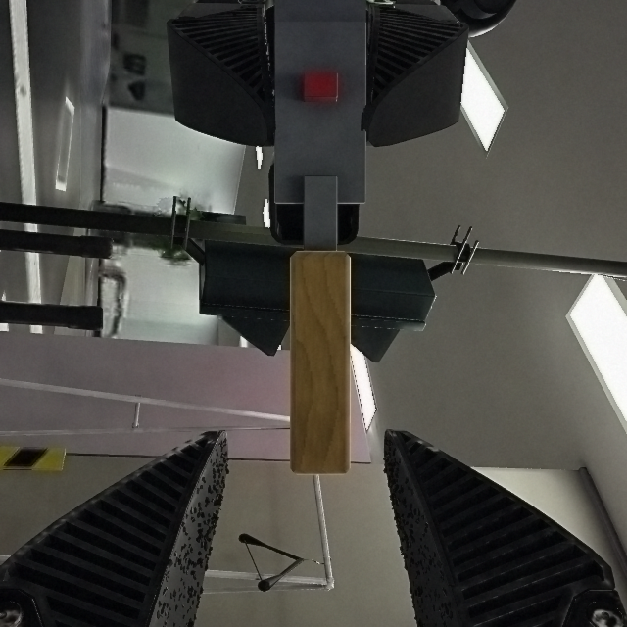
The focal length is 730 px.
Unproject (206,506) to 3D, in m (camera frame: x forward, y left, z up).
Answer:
(0.137, 0.020, -0.036)

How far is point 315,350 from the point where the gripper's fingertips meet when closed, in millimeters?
21

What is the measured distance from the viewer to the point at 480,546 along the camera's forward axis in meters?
0.119

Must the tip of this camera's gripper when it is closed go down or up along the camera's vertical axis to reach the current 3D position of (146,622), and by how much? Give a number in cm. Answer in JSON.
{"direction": "down", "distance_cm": 1.7}

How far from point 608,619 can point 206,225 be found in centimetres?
206.1

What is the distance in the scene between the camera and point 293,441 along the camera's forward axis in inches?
6.67

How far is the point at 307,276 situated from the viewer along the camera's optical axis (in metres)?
0.168

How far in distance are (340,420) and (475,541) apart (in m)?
0.055

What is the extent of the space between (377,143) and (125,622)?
123 millimetres

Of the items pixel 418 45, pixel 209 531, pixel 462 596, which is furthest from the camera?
pixel 418 45

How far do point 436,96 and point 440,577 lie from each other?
0.423ft

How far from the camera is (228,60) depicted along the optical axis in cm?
18.6

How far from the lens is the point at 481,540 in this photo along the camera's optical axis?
119 millimetres

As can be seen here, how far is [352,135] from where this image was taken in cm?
17.6

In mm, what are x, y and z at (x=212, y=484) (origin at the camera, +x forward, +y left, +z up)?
(142, 20, -33)

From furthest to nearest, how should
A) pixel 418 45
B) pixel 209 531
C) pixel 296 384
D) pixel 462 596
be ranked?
pixel 418 45 → pixel 296 384 → pixel 209 531 → pixel 462 596

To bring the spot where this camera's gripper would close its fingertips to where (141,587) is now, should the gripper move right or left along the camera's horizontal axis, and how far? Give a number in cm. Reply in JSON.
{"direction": "left", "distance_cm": 2.5}

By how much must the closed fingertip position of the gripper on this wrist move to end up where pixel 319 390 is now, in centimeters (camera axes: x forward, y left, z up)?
(1.0, -0.3, 1.0)

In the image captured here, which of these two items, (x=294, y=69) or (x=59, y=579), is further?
(x=294, y=69)

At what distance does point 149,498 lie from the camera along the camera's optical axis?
13.2 centimetres

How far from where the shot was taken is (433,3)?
0.768 feet

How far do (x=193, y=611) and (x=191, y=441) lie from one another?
31mm

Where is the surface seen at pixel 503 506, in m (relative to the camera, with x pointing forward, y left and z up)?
(0.130, -0.034, -0.034)

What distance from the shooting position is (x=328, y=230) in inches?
6.82

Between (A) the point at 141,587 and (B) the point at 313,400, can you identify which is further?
(B) the point at 313,400

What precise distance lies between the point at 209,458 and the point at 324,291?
49 mm

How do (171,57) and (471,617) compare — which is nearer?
(471,617)
